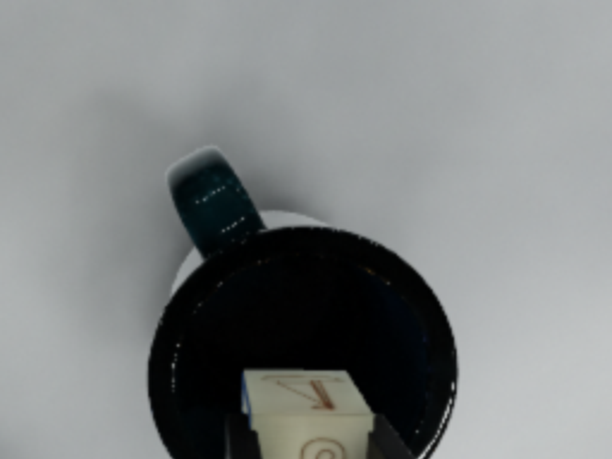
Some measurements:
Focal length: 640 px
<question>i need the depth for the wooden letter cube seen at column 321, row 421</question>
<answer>15.4cm</answer>
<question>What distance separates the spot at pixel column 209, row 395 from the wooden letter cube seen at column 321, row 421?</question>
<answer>12.4cm</answer>
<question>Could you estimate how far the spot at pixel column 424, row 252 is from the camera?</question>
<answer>31.2cm</answer>
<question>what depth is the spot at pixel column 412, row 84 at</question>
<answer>30.0cm</answer>
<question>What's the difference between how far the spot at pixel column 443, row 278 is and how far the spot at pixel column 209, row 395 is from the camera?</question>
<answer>4.9cm</answer>
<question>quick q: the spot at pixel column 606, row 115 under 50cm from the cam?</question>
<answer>Yes</answer>
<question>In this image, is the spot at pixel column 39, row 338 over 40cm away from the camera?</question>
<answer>No</answer>
